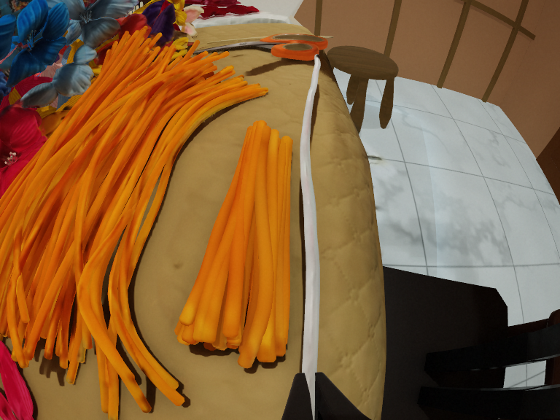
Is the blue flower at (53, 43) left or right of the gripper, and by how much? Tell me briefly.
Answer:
Approximately 9.7in to the left.
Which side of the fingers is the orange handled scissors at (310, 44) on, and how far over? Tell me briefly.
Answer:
Roughly 1.2in to the right.
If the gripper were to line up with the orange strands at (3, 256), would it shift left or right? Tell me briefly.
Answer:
The answer is left.
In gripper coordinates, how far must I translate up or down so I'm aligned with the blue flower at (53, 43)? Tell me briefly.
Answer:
You'd move 9.0in up.
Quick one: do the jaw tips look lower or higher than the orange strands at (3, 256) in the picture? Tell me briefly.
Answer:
In the picture, the jaw tips appear lower than the orange strands at (3, 256).
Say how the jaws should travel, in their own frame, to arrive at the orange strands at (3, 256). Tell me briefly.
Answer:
Shift 6.9in to the left, 1.5in up and 0.3in forward.
